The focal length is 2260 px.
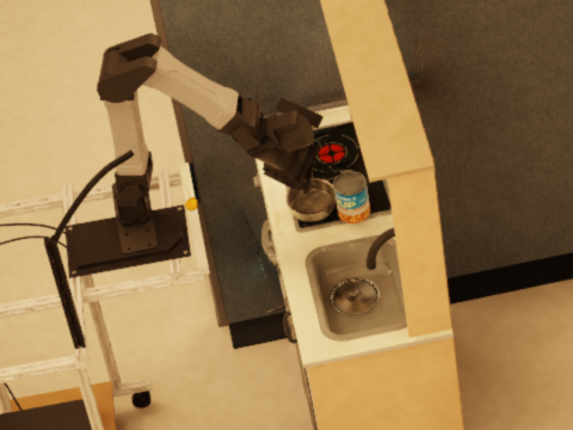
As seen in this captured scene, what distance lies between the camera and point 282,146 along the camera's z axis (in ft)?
13.802

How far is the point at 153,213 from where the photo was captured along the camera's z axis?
14.526ft

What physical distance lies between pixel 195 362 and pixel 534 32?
1.070 meters

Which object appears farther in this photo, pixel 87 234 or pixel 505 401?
pixel 505 401

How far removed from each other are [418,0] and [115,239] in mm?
814

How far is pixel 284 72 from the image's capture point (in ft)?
15.406

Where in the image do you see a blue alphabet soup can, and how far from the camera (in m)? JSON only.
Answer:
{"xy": [355, 210], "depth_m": 4.326}

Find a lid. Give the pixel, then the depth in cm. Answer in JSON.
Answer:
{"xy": [361, 302], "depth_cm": 429.2}

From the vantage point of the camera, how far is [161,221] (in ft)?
14.411

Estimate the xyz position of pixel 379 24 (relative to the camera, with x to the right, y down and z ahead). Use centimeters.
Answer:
(16.8, -34.5, 409.7)

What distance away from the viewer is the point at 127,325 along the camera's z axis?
5.175 m

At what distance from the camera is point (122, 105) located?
415.9cm

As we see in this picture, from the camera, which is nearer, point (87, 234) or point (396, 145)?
point (396, 145)

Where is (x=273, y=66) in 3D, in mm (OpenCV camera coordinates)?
(-26, -308, 4682)

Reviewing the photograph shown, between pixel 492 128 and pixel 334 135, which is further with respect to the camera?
pixel 492 128

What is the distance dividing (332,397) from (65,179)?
152.9cm

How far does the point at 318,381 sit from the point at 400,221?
1.362ft

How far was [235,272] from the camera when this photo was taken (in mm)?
5033

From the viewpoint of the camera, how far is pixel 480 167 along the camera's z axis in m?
4.944
